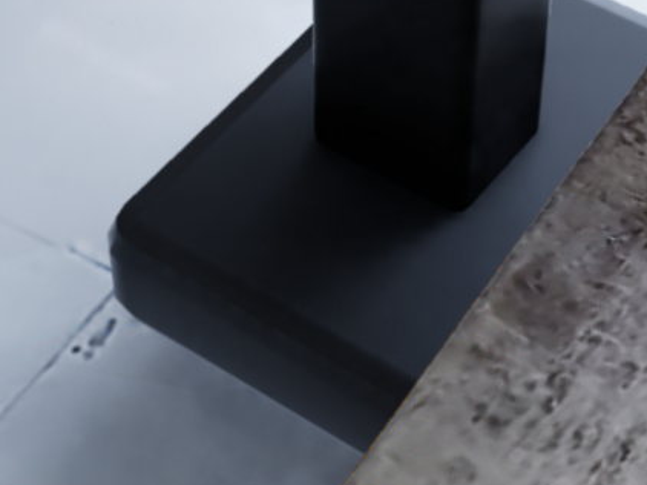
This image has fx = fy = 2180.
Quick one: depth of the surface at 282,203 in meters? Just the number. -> 2.11
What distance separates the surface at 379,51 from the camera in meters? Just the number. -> 2.01
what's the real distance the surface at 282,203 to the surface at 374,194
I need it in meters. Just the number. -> 0.09
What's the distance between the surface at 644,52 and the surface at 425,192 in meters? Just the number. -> 0.30
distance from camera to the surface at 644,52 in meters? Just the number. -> 2.24
